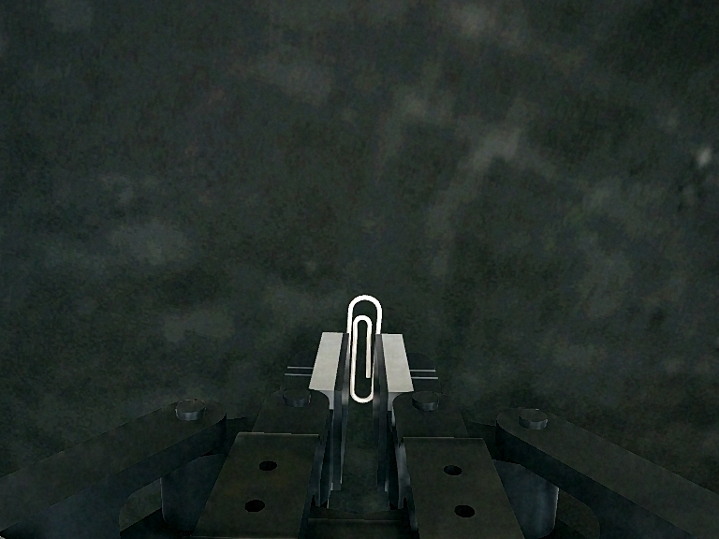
Operator: Please tell me the depth of the paper clip at (353,384) as seen from the camera. I need it in cm.
Robot: Approx. 16.1 cm
Operator: Range to the spot at (401,93) in cm?
Robot: Approx. 15.4 cm
Operator: Find the depth of the spot at (113,211). I need it in cm.
Robot: Approx. 16.2 cm
Operator: Can you tell how far the spot at (469,444) is from the camera in cm?
Robot: Approx. 9.2 cm
Operator: Tell me the distance from the viewpoint to the spot at (107,329). I need it in cm.
Robot: Approx. 17.0 cm
